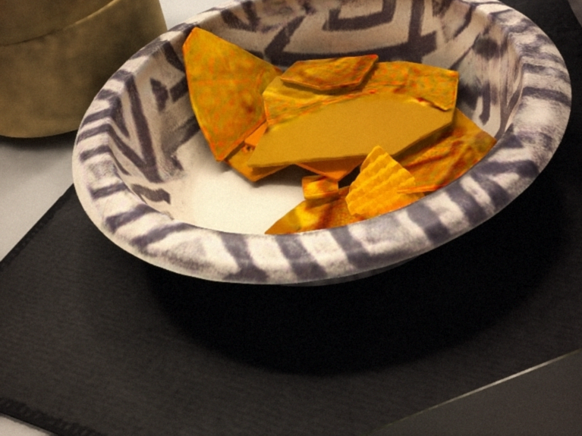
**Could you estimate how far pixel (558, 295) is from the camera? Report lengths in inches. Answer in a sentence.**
That's 9.1 in.

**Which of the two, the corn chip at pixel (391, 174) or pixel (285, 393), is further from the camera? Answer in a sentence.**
The corn chip at pixel (391, 174), it's more distant.

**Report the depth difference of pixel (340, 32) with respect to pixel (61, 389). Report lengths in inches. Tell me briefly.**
Roughly 2.9 in farther from the camera.

